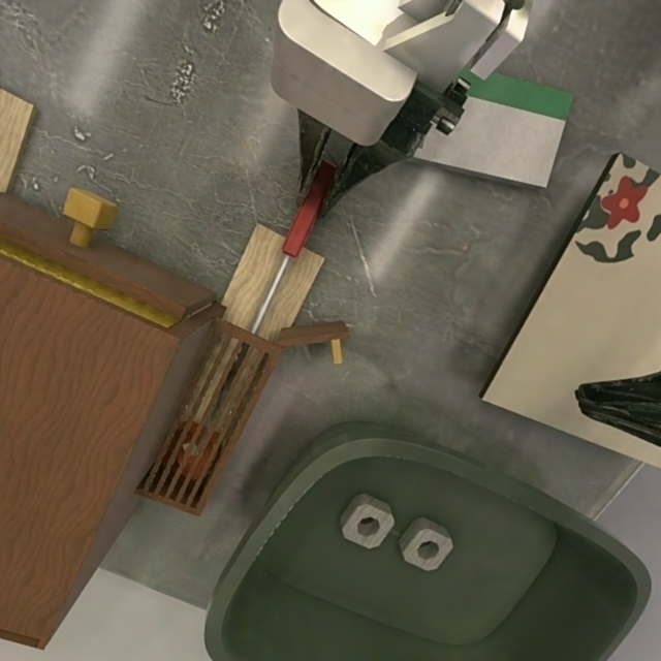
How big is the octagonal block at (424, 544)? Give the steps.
Physical span ≈ 4.4 cm
Edge pixels: (415, 564), (435, 523)
Span in the image = √((435 − 415)² + (564 − 523)²) = 46 px
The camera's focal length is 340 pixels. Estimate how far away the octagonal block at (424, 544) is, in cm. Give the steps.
Depth = focal length × physical span ÷ span in the image = 340 × 4.4 ÷ 46 = 32.5 cm
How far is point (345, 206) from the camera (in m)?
0.278
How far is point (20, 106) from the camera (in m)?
0.243
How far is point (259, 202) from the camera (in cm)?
27.3
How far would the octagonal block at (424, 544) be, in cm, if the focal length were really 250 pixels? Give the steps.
Depth = focal length × physical span ÷ span in the image = 250 × 4.4 ÷ 46 = 23.9 cm
